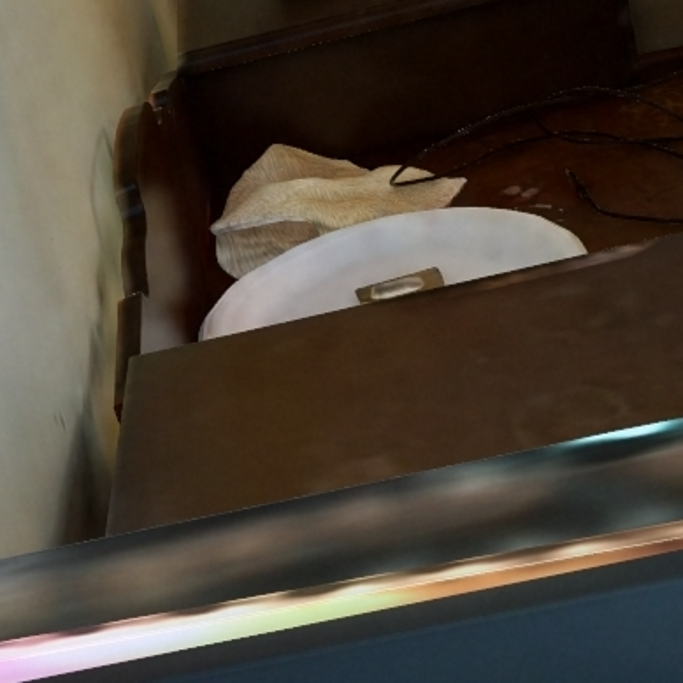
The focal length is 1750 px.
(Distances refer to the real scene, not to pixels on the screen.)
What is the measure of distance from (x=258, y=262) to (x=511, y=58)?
0.308 meters

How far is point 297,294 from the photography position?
47.71 inches

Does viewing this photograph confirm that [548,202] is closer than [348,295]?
No

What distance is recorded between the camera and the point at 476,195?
4.425ft

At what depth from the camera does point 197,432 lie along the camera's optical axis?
86.4cm

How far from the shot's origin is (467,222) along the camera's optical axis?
1222mm

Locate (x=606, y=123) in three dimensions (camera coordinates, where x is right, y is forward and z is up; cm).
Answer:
(21.3, 141.6, 17.5)

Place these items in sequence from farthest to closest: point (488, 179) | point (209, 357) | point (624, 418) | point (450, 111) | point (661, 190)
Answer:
1. point (450, 111)
2. point (488, 179)
3. point (661, 190)
4. point (209, 357)
5. point (624, 418)

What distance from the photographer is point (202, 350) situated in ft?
3.095

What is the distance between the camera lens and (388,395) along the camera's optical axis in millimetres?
853

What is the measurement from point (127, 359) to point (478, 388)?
24.2 centimetres

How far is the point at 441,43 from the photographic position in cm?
144.0

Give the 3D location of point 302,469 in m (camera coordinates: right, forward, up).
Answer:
(-0.018, 0.810, -0.060)

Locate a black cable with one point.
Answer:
(578, 185)

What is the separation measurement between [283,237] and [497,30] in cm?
27.6

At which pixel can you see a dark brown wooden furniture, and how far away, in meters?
[434,39], 1.439 meters

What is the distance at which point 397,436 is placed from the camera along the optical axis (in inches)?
32.18

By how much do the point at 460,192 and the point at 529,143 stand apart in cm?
9.2

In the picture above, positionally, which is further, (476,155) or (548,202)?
(476,155)
